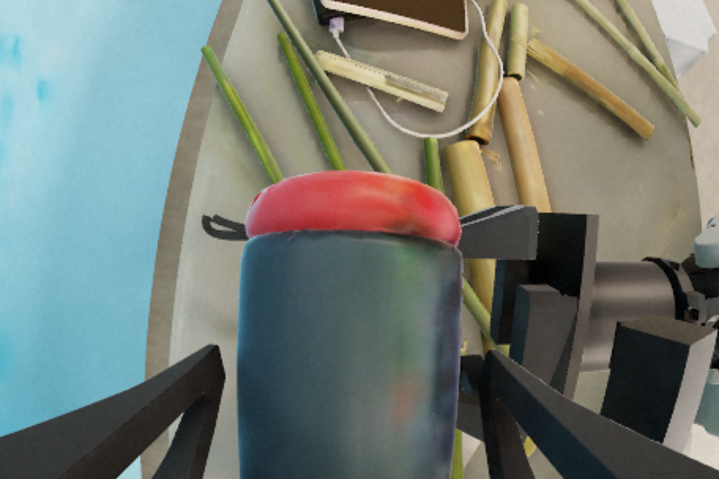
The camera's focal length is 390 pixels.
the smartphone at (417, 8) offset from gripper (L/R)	2.3 in to the right.
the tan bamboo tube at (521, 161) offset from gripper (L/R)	6.4 in to the right.
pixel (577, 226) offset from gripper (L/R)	3.6 in to the right.
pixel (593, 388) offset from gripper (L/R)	9.8 in to the right.
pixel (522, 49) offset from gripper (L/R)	7.2 in to the right.
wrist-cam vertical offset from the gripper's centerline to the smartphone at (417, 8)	5.7 in up.
